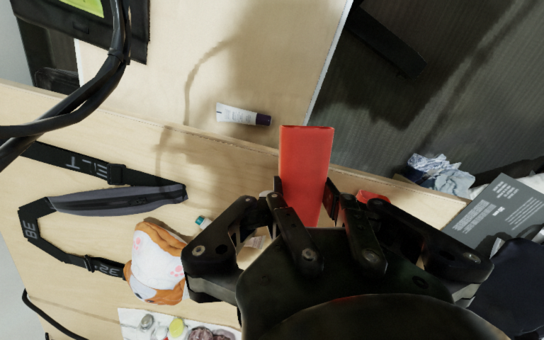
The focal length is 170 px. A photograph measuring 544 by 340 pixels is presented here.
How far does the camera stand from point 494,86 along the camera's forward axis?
0.844 metres

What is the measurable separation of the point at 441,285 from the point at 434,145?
49.29 inches

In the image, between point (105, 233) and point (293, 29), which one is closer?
point (293, 29)

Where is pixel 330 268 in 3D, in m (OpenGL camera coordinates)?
(0.025, -0.041, -0.071)

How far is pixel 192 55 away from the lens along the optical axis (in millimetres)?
234

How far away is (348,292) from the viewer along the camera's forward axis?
6.2 centimetres

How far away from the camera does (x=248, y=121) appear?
0.249 meters

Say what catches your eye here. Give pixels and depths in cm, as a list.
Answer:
- white tube (236, 117): 24.9 cm
- black belt bag (142, 198): 22.0 cm

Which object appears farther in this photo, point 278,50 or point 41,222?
point 41,222

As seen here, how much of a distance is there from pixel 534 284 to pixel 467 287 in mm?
311

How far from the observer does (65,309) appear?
1.132 feet

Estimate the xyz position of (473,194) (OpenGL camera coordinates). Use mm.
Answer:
(1017, -123, -856)

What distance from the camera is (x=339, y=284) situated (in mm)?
65

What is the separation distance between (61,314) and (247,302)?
0.578m

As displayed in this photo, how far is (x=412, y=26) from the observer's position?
2.508ft

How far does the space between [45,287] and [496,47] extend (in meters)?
1.730

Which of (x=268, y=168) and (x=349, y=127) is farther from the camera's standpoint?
(x=349, y=127)

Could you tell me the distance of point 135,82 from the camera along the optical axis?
0.249m
